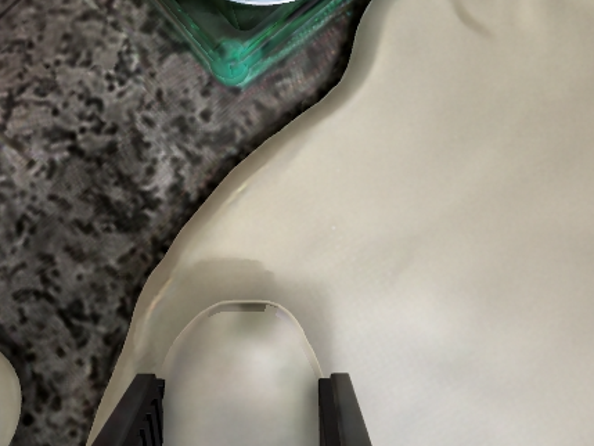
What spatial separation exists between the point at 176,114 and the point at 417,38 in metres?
0.093

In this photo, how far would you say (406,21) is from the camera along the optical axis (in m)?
0.135

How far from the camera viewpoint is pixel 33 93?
0.157 m

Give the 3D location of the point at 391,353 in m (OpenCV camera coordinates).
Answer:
(0.030, 0.042, 0.128)

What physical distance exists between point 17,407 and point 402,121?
0.167 metres

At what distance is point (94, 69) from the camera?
6.24 inches

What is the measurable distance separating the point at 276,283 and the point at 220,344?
41mm

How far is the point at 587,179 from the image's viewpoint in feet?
0.435

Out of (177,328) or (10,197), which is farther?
(10,197)

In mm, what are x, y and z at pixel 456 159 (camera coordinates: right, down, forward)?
(52, -21, 132)

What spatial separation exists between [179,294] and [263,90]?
0.086 meters

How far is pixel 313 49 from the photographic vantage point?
0.160 meters

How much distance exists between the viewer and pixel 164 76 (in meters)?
0.159

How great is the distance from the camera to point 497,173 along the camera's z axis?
0.434 feet

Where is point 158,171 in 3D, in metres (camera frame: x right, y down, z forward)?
(-0.055, -0.020, 0.156)

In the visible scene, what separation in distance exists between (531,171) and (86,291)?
0.547 ft

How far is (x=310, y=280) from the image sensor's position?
12.9 cm

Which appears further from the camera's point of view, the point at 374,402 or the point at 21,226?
the point at 21,226

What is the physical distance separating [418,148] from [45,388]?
16.5 cm

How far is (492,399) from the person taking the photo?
5.02 inches

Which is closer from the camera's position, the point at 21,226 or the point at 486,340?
the point at 486,340
